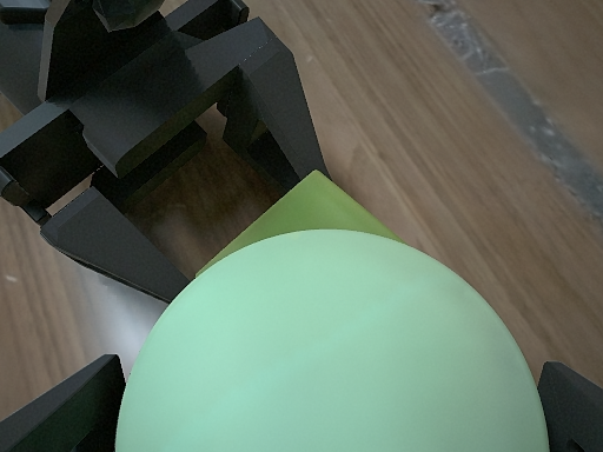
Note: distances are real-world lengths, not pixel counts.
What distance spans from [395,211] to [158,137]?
4.27 inches

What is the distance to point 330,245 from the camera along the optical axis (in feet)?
0.33

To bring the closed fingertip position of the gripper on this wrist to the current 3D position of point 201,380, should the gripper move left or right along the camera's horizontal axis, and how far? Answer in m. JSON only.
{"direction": "left", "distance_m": 0.022}

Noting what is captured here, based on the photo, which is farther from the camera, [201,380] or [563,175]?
[563,175]

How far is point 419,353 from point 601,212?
0.581 ft

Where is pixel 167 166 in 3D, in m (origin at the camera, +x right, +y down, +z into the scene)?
(-0.054, -0.024, 0.210)

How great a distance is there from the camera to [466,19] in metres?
0.28

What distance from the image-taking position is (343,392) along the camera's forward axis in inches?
3.38

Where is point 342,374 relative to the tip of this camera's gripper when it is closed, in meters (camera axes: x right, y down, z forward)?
(0.001, -0.008, -0.023)

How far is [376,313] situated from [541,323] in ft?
0.46

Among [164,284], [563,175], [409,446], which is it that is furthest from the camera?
[563,175]

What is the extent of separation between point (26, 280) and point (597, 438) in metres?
0.21

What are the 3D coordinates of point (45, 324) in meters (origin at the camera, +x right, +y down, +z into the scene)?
(-0.104, 0.040, 0.212)

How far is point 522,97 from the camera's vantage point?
10.00 inches

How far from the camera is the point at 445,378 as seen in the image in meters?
0.09

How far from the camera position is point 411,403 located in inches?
3.34

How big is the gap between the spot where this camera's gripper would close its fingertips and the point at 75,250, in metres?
0.09

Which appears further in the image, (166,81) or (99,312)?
(99,312)

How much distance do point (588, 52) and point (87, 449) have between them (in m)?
0.28

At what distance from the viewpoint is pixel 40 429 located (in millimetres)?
80

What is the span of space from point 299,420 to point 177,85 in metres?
0.12

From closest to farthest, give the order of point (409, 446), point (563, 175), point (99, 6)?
point (409, 446) → point (99, 6) → point (563, 175)

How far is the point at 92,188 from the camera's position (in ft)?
0.50

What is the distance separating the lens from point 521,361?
3.51 inches

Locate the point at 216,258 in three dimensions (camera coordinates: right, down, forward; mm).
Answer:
(-27, 10, 164)

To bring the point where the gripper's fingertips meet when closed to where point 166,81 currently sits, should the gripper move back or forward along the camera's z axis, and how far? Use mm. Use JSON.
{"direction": "forward", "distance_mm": 58}

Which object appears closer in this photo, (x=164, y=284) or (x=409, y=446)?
(x=409, y=446)
